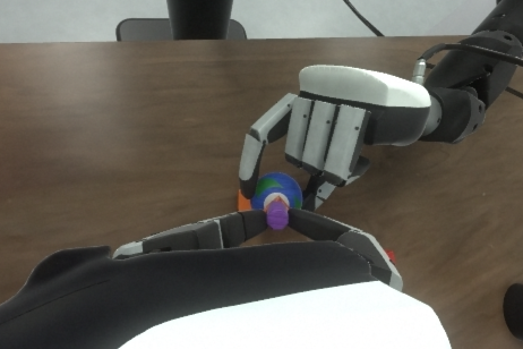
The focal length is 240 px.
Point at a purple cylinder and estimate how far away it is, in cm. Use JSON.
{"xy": [274, 221], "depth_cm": 15.5}
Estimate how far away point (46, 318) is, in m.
0.043
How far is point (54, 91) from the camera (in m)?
0.242
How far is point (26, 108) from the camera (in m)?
0.232
